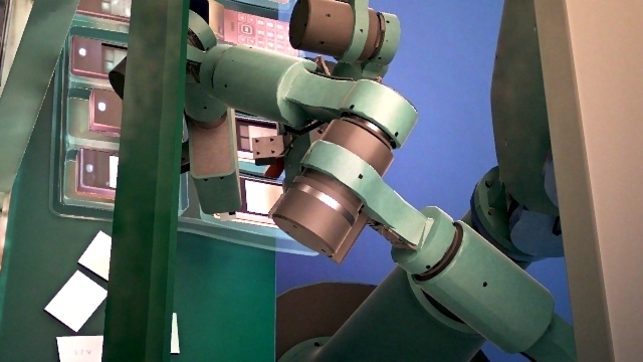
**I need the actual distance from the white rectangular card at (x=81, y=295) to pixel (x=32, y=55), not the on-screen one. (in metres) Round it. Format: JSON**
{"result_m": 0.3}

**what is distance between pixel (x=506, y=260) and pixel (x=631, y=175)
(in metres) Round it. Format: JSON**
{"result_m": 0.5}

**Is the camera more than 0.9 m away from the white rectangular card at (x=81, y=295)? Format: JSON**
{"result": true}

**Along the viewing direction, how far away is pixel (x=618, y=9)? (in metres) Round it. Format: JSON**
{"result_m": 0.9}

